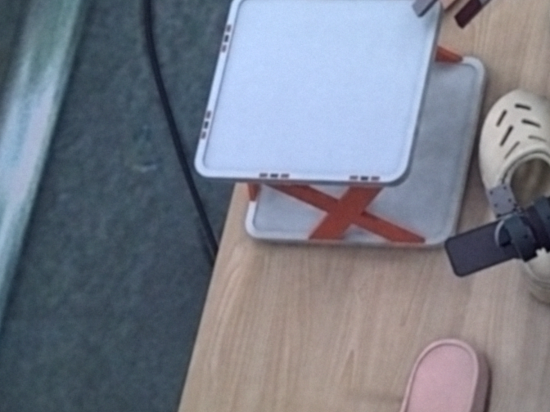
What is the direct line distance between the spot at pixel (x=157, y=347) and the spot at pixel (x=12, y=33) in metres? ~0.59 m
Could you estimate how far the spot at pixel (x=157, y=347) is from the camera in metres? ~5.37 m
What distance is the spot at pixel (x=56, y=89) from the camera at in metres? ~5.62 m
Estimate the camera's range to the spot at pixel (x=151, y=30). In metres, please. ~5.60 m
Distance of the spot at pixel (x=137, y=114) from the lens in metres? ~5.55 m
